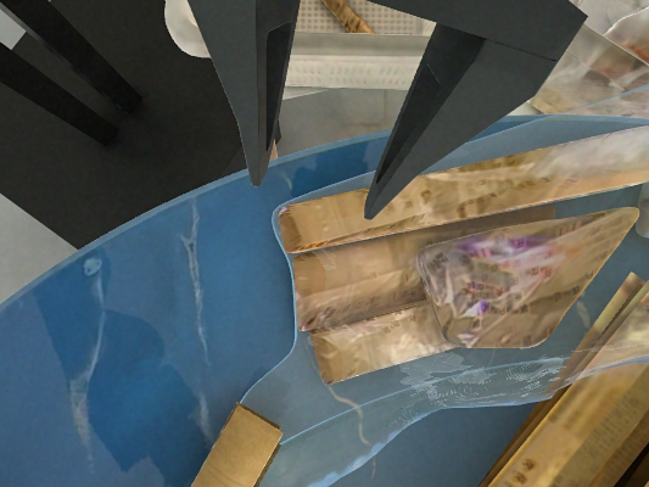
How far away from the viewer does the tan paper sleeve at 330,354 sit? Reply in plain English.
Somewhere near 22.8 centimeters.
How far away from the viewer does the long yellow-brown packet at 240,444 sit? Reply in plain English.
Somewhere near 19.9 centimeters.
How far away from the viewer does the spot at 638,423 sit? Reply in plain English.
Somewhere near 20.1 centimeters.
